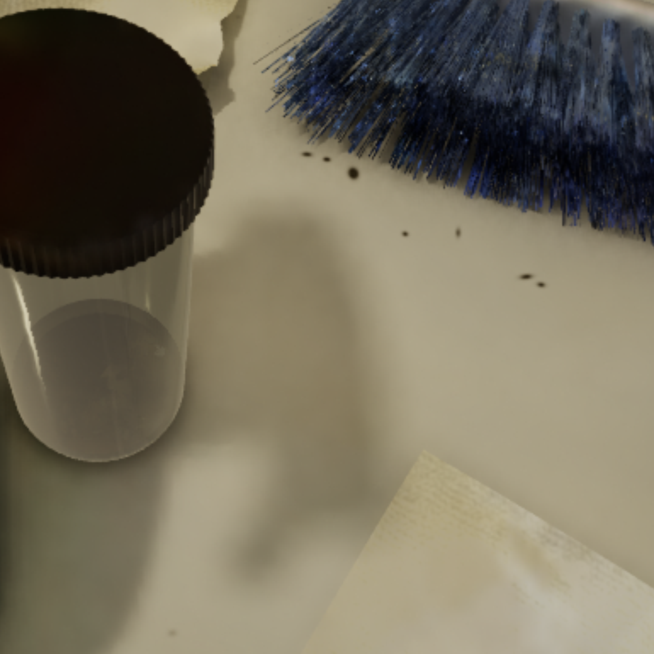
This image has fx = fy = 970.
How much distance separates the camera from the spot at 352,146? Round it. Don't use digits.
thirty centimetres
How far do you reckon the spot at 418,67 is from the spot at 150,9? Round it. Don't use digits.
ten centimetres
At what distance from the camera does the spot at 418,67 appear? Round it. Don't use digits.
twenty-seven centimetres
